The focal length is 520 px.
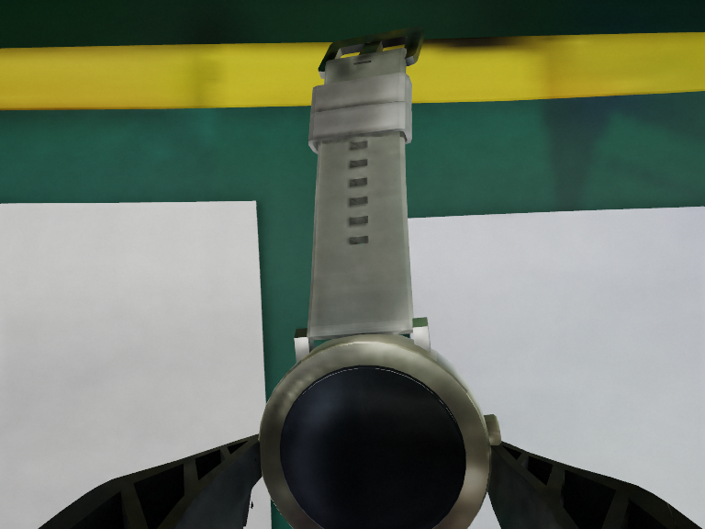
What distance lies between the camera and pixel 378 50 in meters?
0.14

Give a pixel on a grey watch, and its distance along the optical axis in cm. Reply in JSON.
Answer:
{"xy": [364, 465], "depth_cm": 10.2}

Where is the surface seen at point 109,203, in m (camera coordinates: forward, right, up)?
(0.232, -0.109, 0.027)

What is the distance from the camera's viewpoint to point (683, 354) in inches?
10.25

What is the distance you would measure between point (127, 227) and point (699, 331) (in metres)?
0.28

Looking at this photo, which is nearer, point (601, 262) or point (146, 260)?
point (146, 260)

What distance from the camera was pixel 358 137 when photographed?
0.423 ft

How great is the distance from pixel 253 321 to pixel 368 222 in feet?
0.44

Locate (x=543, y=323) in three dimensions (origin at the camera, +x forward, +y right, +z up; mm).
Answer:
(253, 94, -29)

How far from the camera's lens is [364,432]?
10.2 cm

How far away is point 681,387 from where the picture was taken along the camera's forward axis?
260mm

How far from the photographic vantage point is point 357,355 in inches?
3.97

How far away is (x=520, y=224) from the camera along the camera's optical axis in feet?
0.82

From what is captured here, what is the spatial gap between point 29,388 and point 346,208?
0.625ft

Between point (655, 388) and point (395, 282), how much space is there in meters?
0.21

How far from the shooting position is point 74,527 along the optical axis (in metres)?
0.07

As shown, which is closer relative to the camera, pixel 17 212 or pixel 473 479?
pixel 473 479

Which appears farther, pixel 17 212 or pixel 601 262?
pixel 601 262
